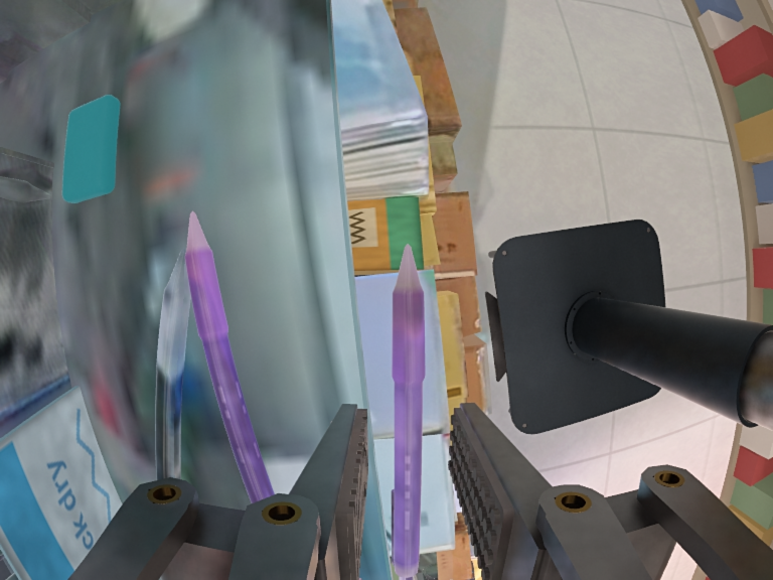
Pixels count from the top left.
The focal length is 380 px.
**What horizontal-and-vertical displacement aligns the gripper with the purple pen located at [407, 293]? Reply in plain English.**
0 mm left and 44 mm up in the gripper frame.

**Tell me the sideways offset of the pen located at [177, 340] relative to the end effector. Reply in plain English.**
Something like 81 mm left.

**Along the approach axis only, how far from the fingertips to the purple pen located at [407, 293]? Reply in plain English.**
About 15 mm along the axis.

**Shift the hand to face the cyan eraser located at [80, 167]: how much over and up or down? Reply in plain English.**
132 mm left and 95 mm up should do it.

**Pixel [178, 355] within 40 mm of the fingers' ends?**
No

**Is the pointing axis of your fingers within 20 mm of pixel [409, 265]?**
No

**how far r the fingers from pixel [408, 532]
Reply in plain English.**
roughly 49 mm

**How far above or below the gripper's pointing line is the pen located at [177, 340] in the wrist camera image? Reply in plain English.**
Jog 27 mm up.

